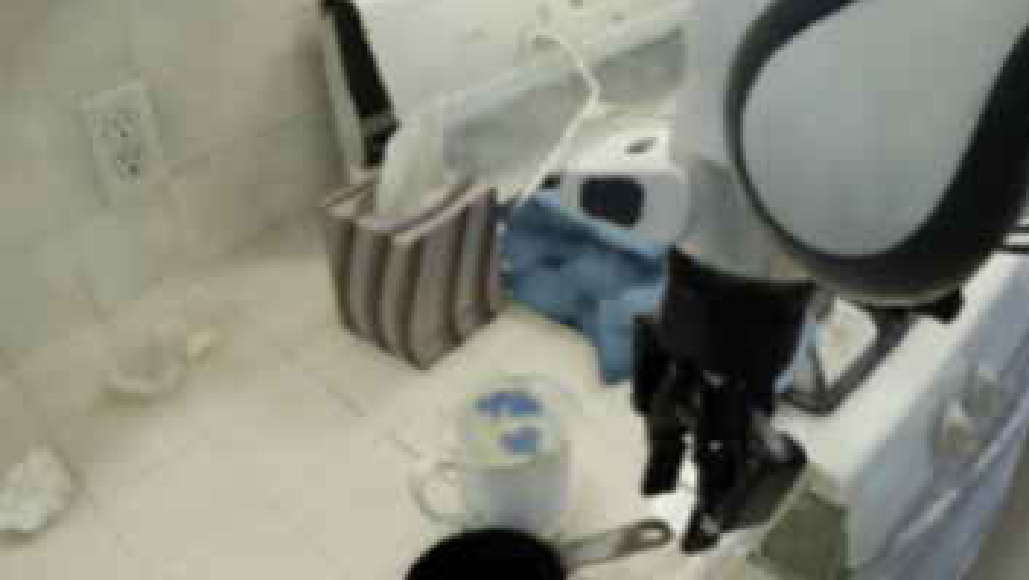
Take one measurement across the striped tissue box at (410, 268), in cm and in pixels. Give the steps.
Actual span ≈ 15.2 cm
Endpoints: (332, 285), (500, 249)
Apparent span = √((500 - 332)² + (285 - 249)²) = 172 px
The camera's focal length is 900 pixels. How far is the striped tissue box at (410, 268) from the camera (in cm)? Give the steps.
Distance from the camera = focal length · actual span / apparent span = 900 · 15.2 / 172 = 79.5 cm
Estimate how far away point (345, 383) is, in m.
0.756
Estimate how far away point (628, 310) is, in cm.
73.2
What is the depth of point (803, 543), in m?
0.693
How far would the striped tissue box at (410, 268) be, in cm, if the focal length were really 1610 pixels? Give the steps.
Distance from the camera = focal length · actual span / apparent span = 1610 · 15.2 / 172 = 142.3 cm
